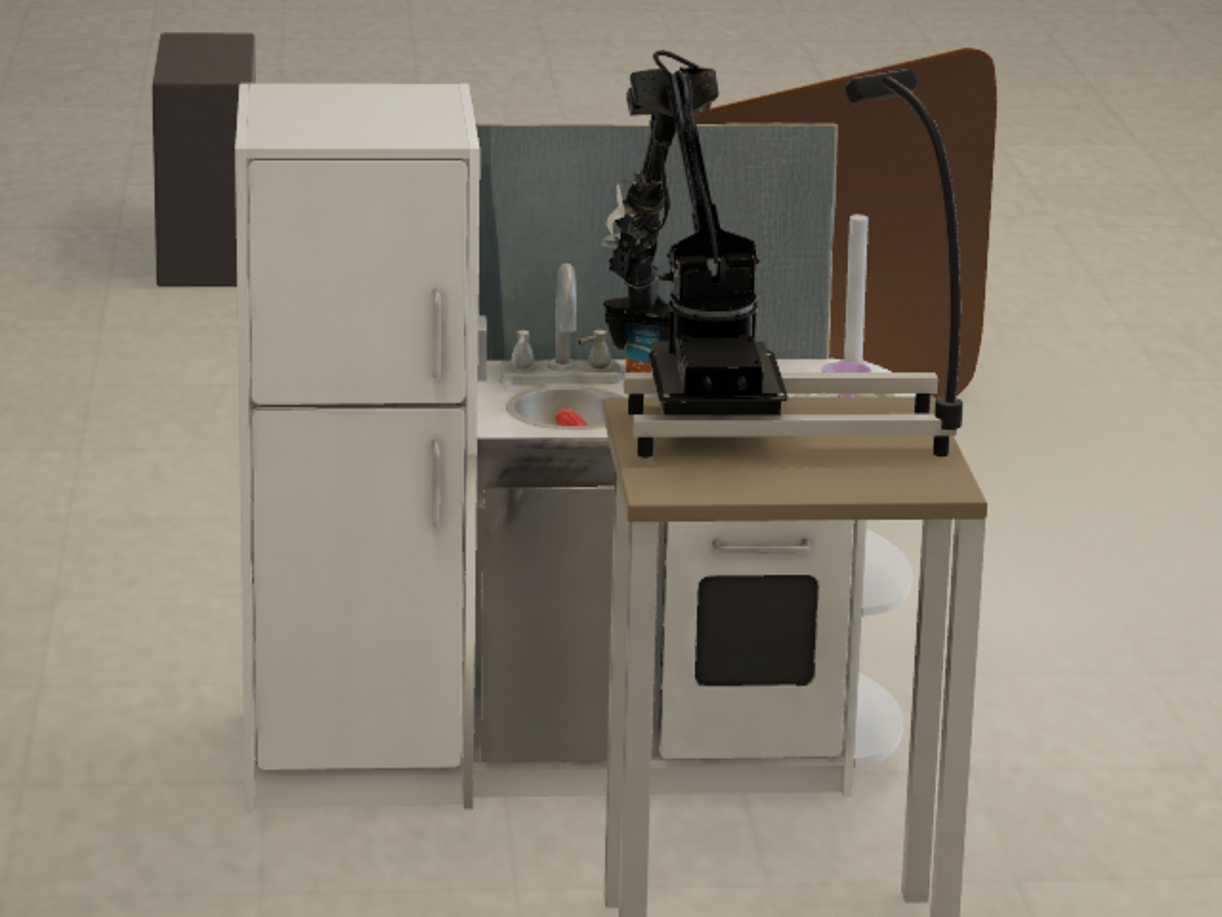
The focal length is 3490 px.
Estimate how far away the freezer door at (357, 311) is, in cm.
437.7
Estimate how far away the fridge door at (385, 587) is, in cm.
433.3
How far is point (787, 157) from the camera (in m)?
4.555
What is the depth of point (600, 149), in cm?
453.0
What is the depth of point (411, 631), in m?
4.368
